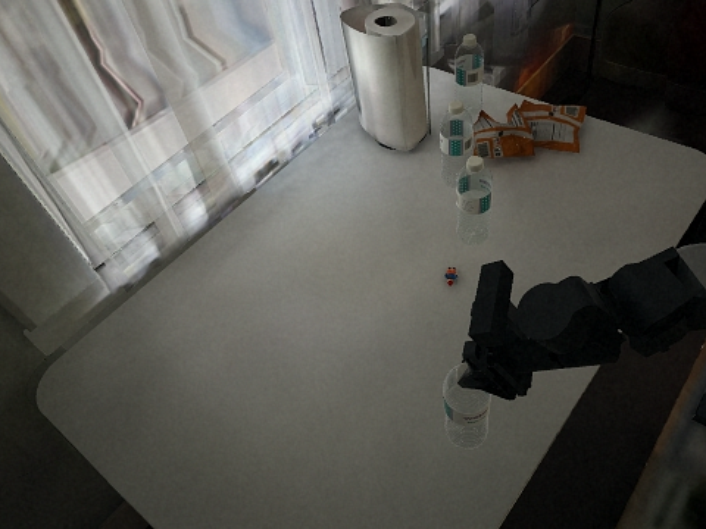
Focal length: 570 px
What's the as-the-crow-flies distance from the paper towel roll at x=394, y=74 to pixel x=565, y=503?
1) 225.5 in 2) 102.9 in 3) 47.0 in 4) 494.0 in
-> 3
I'd like to know the distance between the orange snack bag at x=494, y=143 and the water bottle at x=480, y=190.
1) 11.1 in 2) 19.4 in 3) 6.3 in
-> 1
The water bottle at x=480, y=190 or the orange snack bag at x=494, y=143: which one is nearer the camera?
1) the orange snack bag 2) the water bottle
-> 2
What is the distance between the camera and pixel x=565, y=503?
1) 126.2 in 2) 60.1 in 3) 87.1 in 4) 41.4 in
-> 2
